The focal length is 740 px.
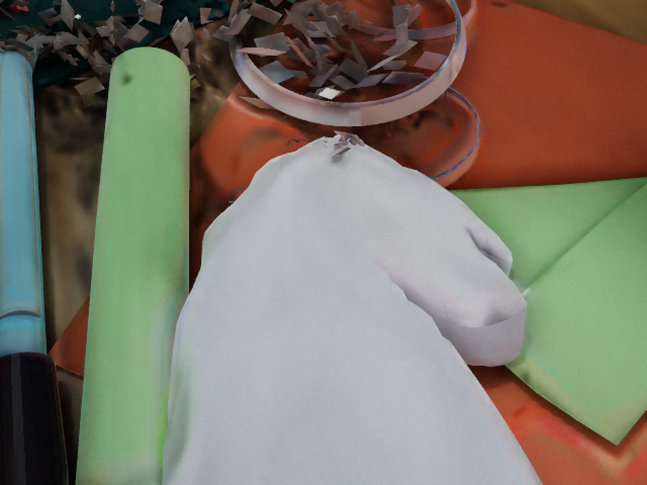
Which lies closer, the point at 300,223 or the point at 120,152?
the point at 300,223

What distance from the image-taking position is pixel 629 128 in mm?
261

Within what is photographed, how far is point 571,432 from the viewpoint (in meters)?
0.205

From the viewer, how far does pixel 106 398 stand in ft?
0.603

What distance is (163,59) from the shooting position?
0.815ft

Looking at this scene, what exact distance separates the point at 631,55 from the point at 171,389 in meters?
0.211

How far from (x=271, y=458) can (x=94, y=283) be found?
7.6 centimetres

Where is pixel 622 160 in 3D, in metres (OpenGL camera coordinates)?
(0.103, 0.028, -0.254)

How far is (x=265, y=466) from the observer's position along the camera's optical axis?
16.5 cm

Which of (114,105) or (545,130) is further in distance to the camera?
(545,130)

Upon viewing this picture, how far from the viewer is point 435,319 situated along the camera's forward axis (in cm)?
19.7

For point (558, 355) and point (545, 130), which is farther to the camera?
point (545, 130)

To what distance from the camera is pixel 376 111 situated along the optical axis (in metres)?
0.252

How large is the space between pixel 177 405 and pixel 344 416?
4.3cm

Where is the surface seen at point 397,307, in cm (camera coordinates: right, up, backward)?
(1.8, -1.6, -18.0)

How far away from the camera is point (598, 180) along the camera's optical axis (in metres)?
0.250

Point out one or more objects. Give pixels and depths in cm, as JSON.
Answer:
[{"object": "light green paper tube", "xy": [122, 352], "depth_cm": 19.0}, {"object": "translucent tape ring", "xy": [278, 96], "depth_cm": 25.6}]

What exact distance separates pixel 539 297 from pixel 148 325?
0.376 feet
